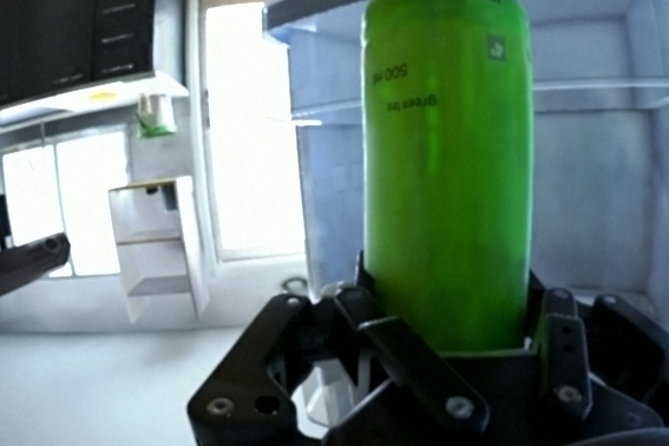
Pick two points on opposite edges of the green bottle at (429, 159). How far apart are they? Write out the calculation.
True span ≈ 5.8 cm
Edge pixels: (364, 159), (533, 159)
Span in pixels = 533 − 364 = 169 px
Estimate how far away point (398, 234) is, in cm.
12.3
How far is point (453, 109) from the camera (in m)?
0.110
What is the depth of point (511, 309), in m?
0.115
